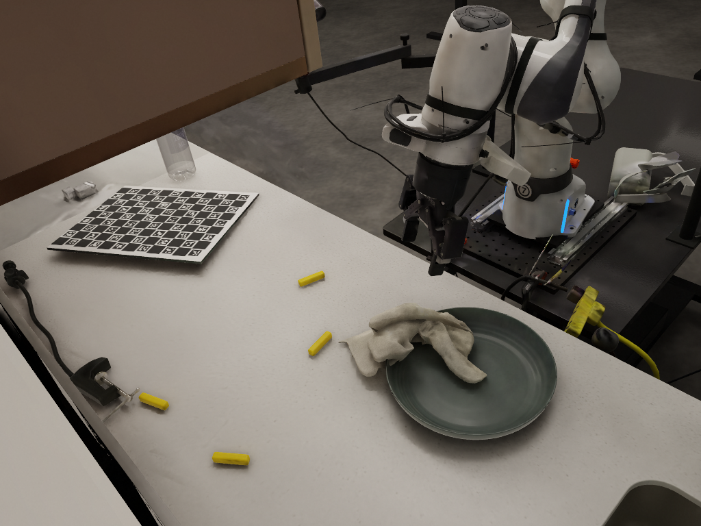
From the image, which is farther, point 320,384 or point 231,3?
point 320,384

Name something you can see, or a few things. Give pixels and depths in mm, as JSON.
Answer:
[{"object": "water bottle", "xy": [171, 146], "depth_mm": 1413}, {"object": "beige towel", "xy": [369, 355], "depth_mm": 907}, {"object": "checkerboard calibration board", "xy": [150, 225], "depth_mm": 1292}, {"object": "brown rectangular panel", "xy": [308, 15], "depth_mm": 560}, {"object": "yellow block", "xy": [233, 461], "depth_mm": 805}]

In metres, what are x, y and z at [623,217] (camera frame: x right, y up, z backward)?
(0.614, 0.102, -1.305)

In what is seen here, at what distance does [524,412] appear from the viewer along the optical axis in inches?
32.29

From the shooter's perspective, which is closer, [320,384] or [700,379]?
[320,384]

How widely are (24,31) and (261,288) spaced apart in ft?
2.429

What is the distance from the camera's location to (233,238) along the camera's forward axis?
1.255 meters

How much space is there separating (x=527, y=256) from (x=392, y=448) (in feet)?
1.958

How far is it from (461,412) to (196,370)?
43.4 centimetres

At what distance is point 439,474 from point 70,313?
76.2 centimetres

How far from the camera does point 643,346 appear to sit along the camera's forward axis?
1834 millimetres

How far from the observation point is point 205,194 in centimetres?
140.1

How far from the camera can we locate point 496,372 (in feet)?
2.894

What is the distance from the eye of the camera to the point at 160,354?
0.999 metres

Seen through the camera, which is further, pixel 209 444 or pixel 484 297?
pixel 484 297

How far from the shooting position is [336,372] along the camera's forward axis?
925 millimetres

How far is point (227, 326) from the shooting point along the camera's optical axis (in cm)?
103.7

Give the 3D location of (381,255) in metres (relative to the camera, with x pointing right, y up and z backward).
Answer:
(0.062, 0.014, -1.151)
